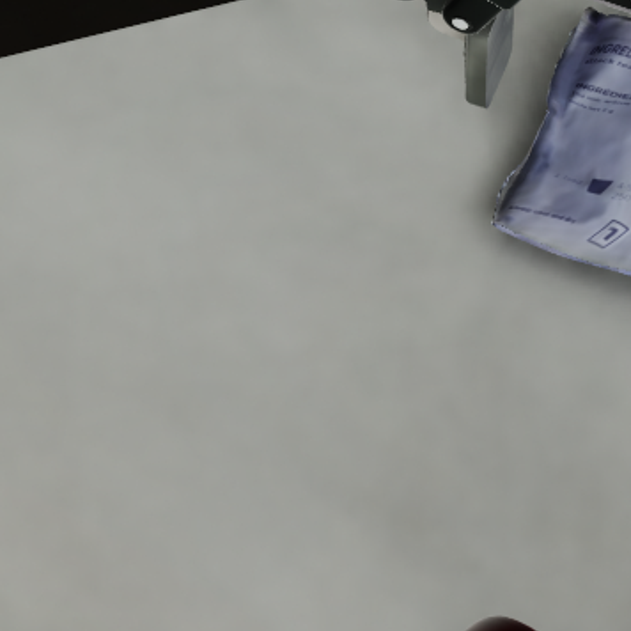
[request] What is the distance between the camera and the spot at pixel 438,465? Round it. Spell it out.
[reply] Ninety-four centimetres
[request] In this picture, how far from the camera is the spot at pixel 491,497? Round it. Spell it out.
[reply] Ninety-four centimetres
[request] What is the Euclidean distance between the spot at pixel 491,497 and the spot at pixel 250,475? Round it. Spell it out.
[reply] Seven centimetres
